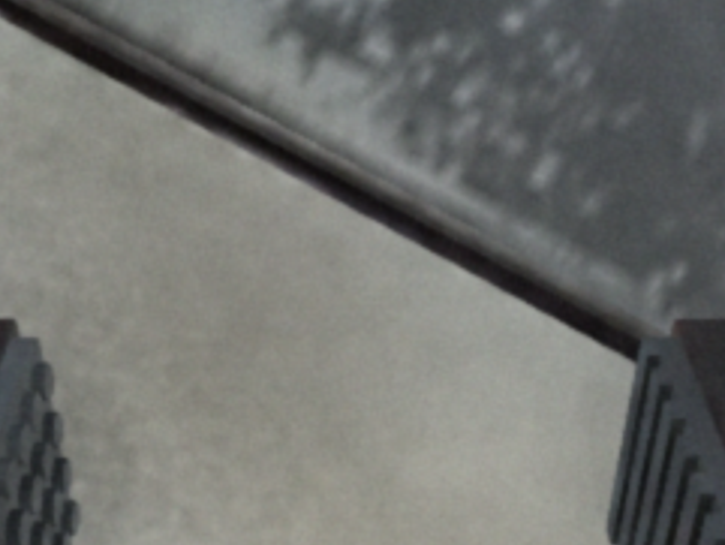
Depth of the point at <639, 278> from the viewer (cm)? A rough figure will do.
14
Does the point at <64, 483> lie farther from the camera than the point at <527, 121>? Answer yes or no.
no
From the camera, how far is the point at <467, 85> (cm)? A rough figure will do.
15
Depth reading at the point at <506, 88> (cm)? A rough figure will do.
15
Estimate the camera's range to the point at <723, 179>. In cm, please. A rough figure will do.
15
